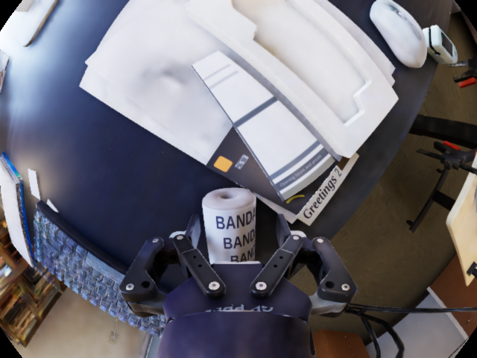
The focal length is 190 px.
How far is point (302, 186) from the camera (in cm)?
17.7
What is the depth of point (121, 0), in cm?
11.5
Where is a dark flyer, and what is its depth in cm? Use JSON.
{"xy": [241, 167], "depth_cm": 17.5}
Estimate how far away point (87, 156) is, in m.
0.17
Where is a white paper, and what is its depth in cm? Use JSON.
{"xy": [139, 57], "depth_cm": 13.9}
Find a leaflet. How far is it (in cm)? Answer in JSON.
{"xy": [242, 95], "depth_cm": 15.1}
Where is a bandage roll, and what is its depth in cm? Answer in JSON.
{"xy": [232, 213], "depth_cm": 14.6}
